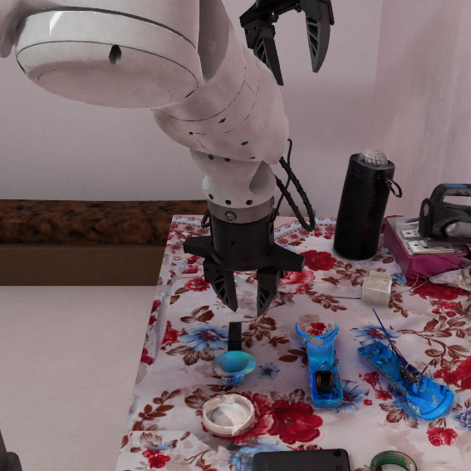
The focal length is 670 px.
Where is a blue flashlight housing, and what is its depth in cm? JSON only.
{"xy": [429, 408], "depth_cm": 84.2}
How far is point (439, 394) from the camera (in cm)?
84.6
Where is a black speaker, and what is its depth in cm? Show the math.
Position in the image: (375, 179)
Endpoints: (357, 260), (382, 150)
Apparent size = √((382 - 357)² + (260 - 150)²) = 113 px
Real size ≈ 19.0 cm
Distance from the camera = focal length × real size / apparent size = 670 × 19.0 / 113 = 112.7 cm
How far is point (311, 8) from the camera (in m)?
0.876
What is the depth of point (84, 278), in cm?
247.7
